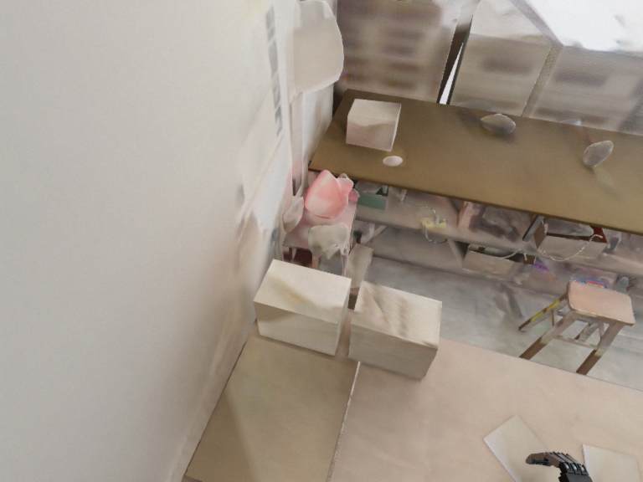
Quick one: depth of the spot at pixel <615, 267>? [m] Leave out the unit. -> 2.39
Not the pixel distance, the real one: how far is the small wooden stool located at <599, 309> from the pink bag located at <326, 199>? [m] Leave out the unit. -> 1.53
Please report the distance between the lens and the pink bag located at <326, 199>. [m] Leave out the unit. -> 2.12
What is the depth value of the small wooden stool located at <599, 309>? [m] Leave out the unit. -> 2.08
